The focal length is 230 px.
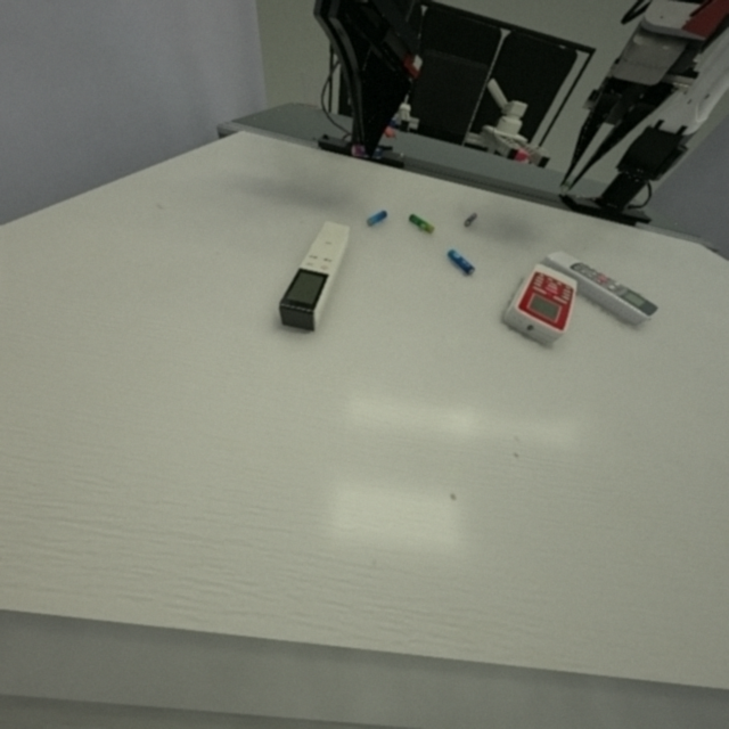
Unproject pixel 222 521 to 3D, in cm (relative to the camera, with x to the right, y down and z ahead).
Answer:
(-6.5, 7.2, 10.7)

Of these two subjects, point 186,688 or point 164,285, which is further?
point 164,285

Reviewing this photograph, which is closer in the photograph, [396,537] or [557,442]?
[396,537]

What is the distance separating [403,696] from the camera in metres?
0.093

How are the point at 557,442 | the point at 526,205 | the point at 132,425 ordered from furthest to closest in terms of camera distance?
1. the point at 526,205
2. the point at 557,442
3. the point at 132,425

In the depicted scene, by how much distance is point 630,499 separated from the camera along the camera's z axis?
0.479ft

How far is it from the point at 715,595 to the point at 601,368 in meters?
0.157

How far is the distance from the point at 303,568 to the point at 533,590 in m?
0.108

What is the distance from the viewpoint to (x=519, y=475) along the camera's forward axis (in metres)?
0.144

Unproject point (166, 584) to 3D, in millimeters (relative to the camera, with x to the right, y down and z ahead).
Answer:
(-78, 87, 93)

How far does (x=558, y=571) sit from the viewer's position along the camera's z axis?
11.7 centimetres

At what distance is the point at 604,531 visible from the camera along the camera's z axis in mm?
132

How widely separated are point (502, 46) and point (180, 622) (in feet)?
7.993

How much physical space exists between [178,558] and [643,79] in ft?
1.702

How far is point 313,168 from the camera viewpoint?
1.412 ft

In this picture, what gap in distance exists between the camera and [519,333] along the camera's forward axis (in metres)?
0.231

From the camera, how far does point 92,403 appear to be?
0.419ft
